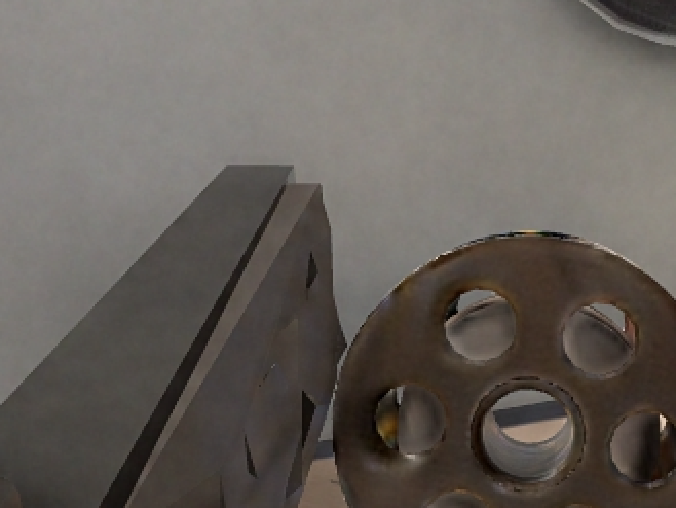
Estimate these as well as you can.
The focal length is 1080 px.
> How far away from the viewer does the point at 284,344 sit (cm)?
5.7 cm.
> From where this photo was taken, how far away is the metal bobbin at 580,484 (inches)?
2.7 in.
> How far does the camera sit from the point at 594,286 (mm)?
68 mm.
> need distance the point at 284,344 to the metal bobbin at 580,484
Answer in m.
0.024 m.
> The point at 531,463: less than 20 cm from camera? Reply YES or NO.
YES.
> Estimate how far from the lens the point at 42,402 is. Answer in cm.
4.7 cm.
